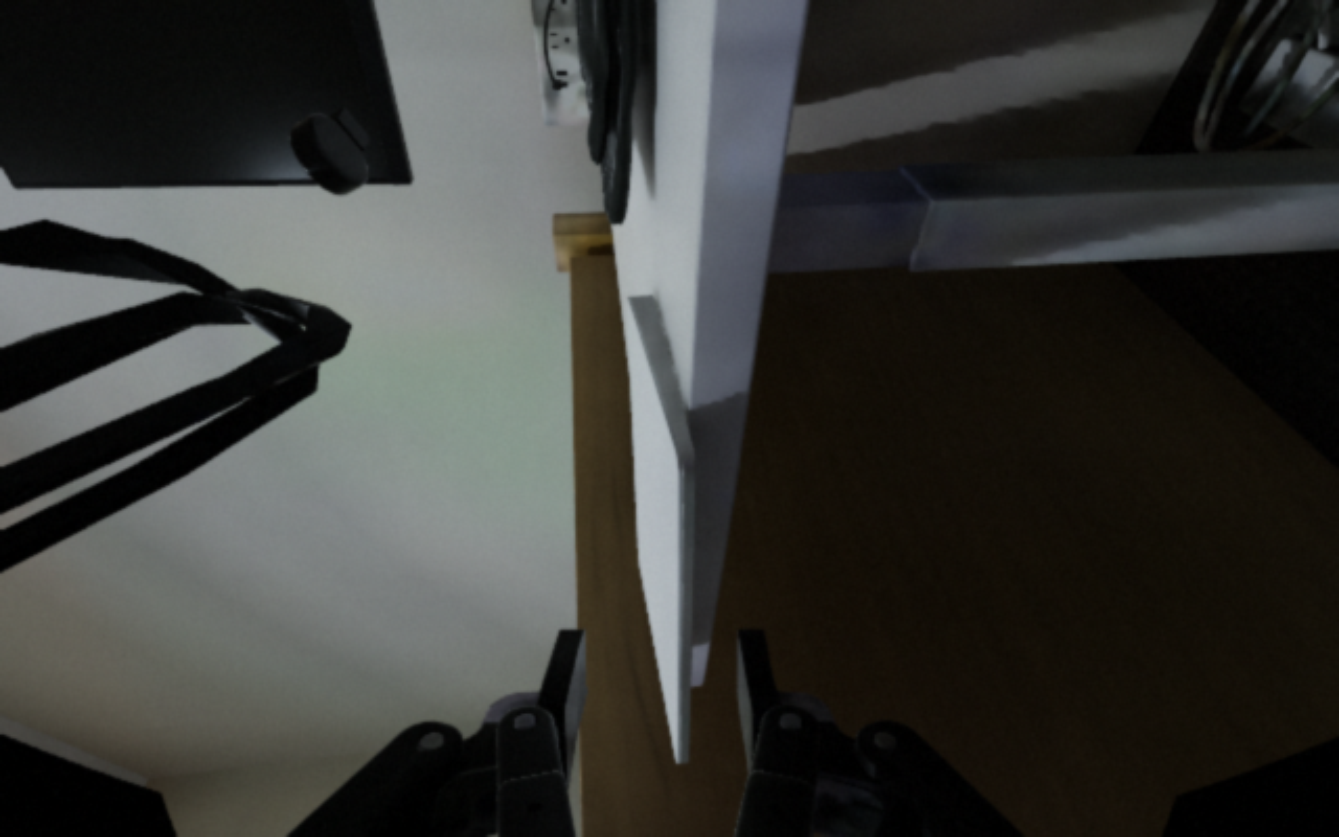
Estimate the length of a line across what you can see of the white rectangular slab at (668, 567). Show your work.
Real size ≈ 17.5 cm
Endpoints: (657, 313), (678, 763)
Apparent size = √((678 − 657)² + (763 − 313)²) = 450 px
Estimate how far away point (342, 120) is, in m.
0.09
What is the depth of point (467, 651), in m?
1.91
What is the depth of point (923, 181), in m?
0.55
